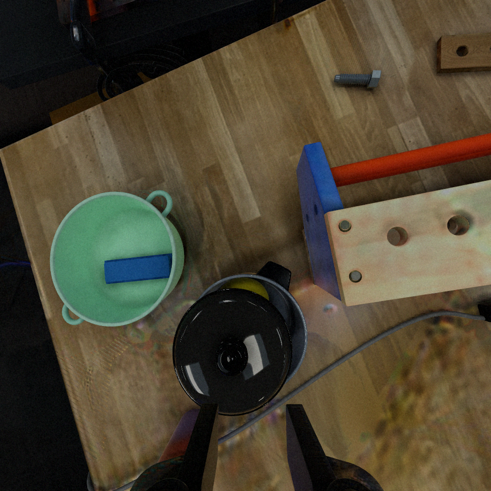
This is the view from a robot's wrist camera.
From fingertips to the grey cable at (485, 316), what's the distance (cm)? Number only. 31.4
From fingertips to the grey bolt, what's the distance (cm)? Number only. 36.1
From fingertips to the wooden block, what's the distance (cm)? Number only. 44.3
